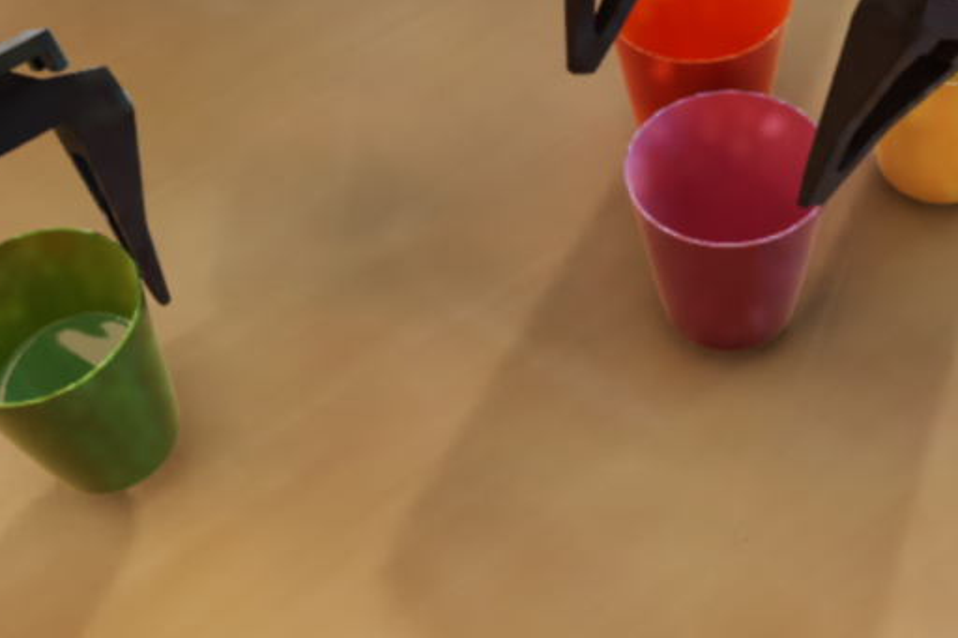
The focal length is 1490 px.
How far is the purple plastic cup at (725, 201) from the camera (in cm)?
58.1
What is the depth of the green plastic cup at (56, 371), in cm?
50.8
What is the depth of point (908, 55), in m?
0.437
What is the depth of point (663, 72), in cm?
58.8
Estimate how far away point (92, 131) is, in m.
0.479
